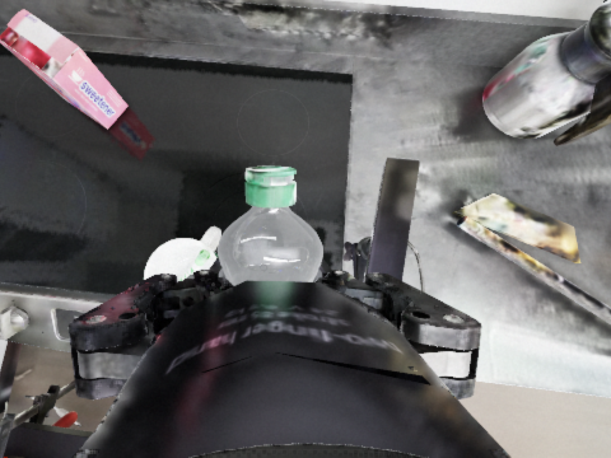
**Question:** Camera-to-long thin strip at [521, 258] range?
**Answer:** 22.4 inches

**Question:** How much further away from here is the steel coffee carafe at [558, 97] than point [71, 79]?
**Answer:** 6.2 inches

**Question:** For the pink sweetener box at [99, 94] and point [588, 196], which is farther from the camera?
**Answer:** point [588, 196]

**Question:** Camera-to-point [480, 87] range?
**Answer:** 25.6 inches

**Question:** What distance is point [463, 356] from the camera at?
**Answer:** 3.9 inches

